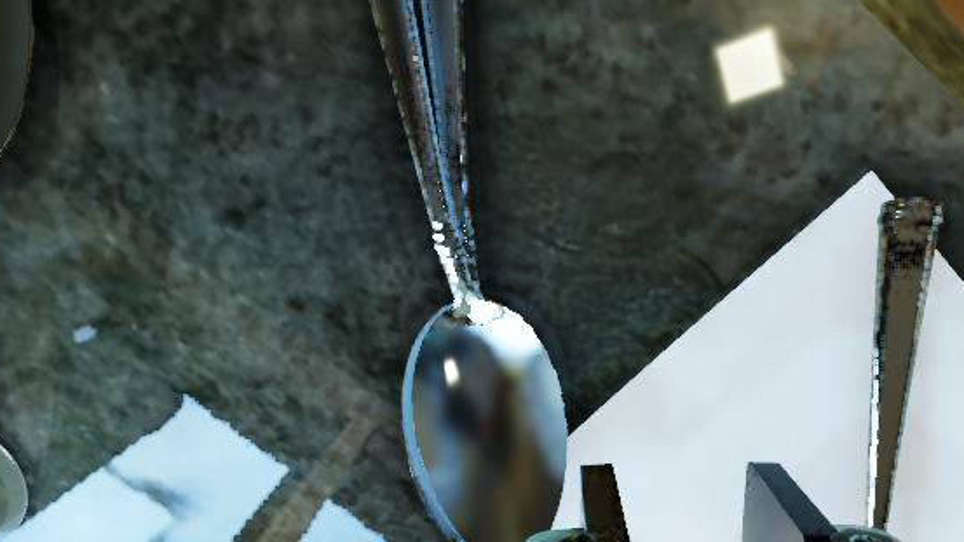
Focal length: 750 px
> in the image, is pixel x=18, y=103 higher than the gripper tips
yes
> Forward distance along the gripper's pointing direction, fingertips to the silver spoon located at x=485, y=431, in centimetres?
approximately 4.1 cm
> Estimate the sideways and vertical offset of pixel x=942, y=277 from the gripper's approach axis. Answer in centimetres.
right 7.7 cm, then up 4.4 cm
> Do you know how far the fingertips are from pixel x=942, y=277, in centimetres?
approximately 9.9 cm
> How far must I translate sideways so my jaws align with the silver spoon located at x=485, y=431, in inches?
left 1.8 in
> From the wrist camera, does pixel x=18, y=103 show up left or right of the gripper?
left
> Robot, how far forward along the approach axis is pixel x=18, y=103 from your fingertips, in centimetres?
approximately 3.3 cm
